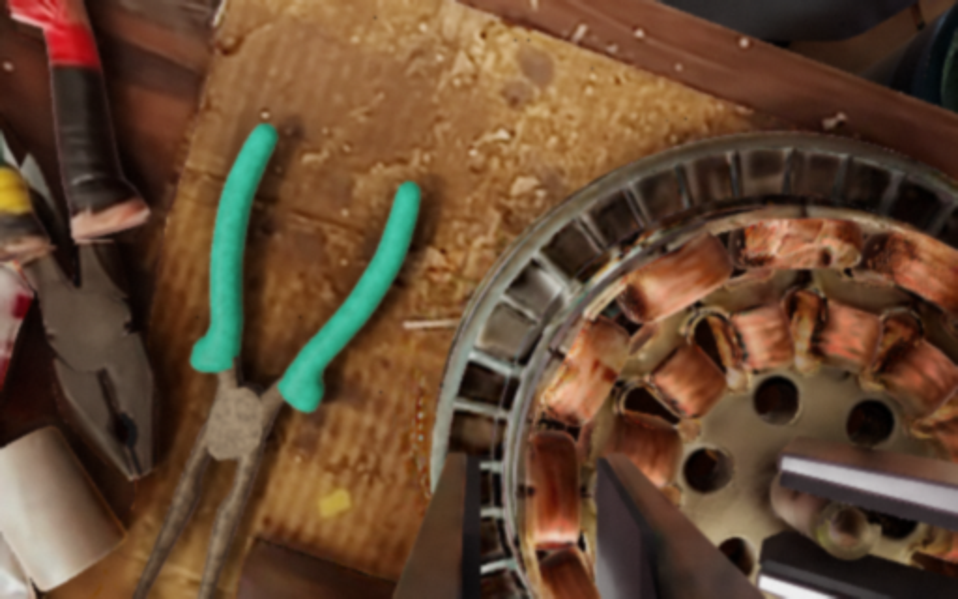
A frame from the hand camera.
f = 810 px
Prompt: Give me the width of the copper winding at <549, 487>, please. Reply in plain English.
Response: That'd be about 0.5 inches.

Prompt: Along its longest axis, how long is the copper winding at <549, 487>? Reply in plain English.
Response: It measures roughly 1.1 inches.

